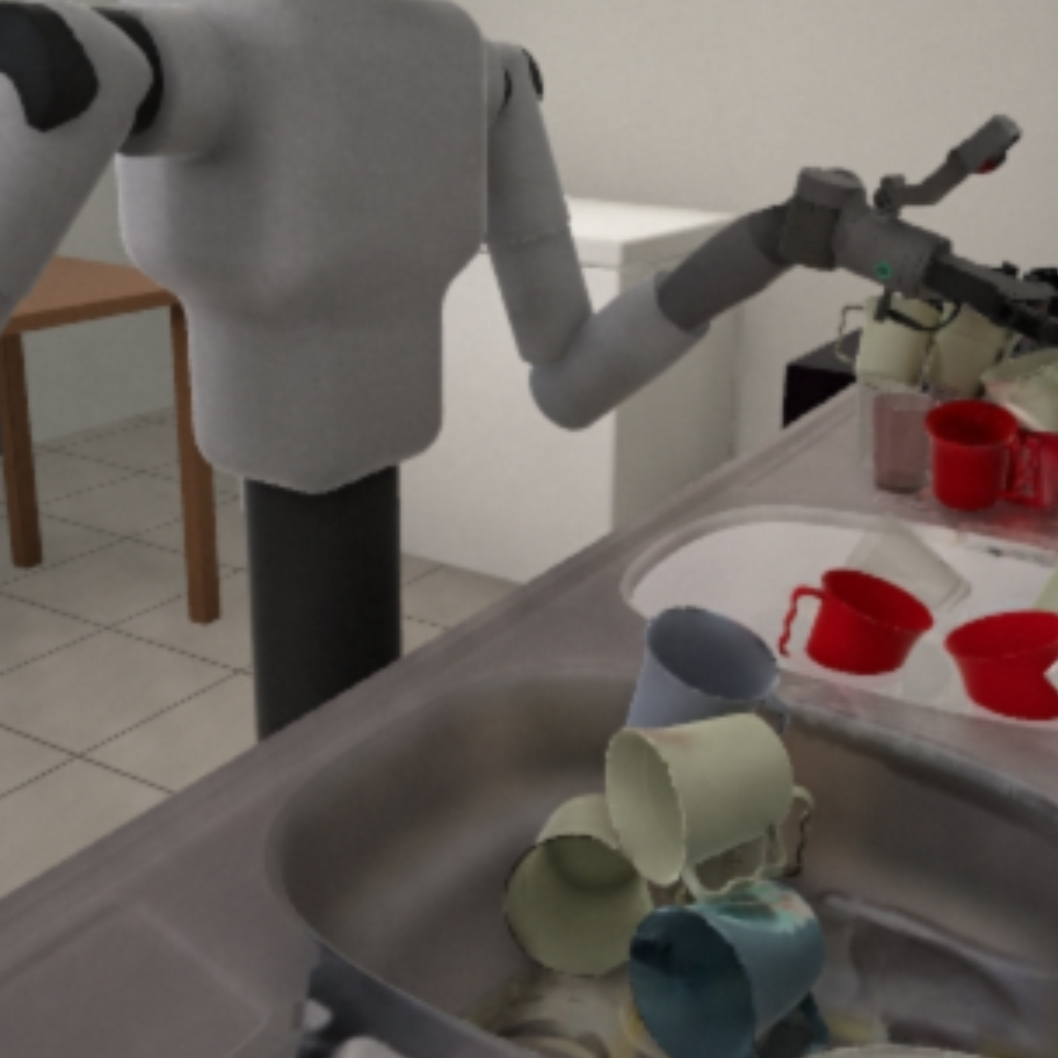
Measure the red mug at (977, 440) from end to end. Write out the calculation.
Physical span ≈ 11.0 cm
Edges: (973, 400), (984, 507)
Span in pixels = √((984 − 973)² + (507 − 400)²) = 108 px
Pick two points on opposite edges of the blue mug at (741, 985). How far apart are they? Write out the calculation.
Physical span ≈ 10.5 cm
Edges: (641, 1012), (824, 963)
Span in pixels = √((824 − 641)² + (1012 − 963)²) = 189 px
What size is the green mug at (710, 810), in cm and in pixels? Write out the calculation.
Physical span ≈ 10.9 cm
Edges: (612, 823), (793, 800)
Span in pixels = √((793 − 612)² + (823 − 800)²) = 182 px
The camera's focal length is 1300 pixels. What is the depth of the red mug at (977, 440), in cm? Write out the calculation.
Depth = focal length × physical span / span in pixels = 1300 × 11.0 / 108 = 132.4 cm
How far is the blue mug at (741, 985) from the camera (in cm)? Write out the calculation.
Depth = focal length × physical span / span in pixels = 1300 × 10.5 / 189 = 72.2 cm
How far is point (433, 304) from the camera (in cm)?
108.4
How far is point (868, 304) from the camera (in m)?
1.37
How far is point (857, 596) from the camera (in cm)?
100.9
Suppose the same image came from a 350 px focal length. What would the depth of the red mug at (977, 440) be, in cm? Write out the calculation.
Depth = focal length × physical span / span in pixels = 350 × 11.0 / 108 = 35.6 cm
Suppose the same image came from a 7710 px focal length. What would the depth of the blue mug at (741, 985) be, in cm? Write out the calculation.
Depth = focal length × physical span / span in pixels = 7710 × 10.5 / 189 = 428.3 cm
